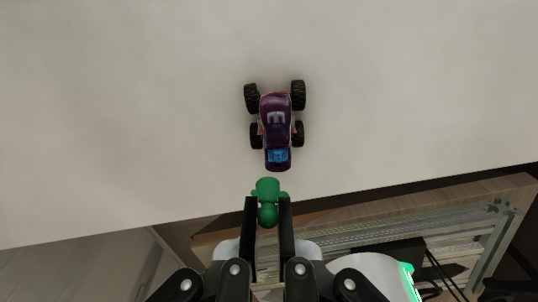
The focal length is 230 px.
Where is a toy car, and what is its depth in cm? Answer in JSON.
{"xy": [278, 131], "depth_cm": 19.2}
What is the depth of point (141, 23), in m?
0.186
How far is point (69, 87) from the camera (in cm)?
21.7
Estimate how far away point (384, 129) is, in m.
0.249
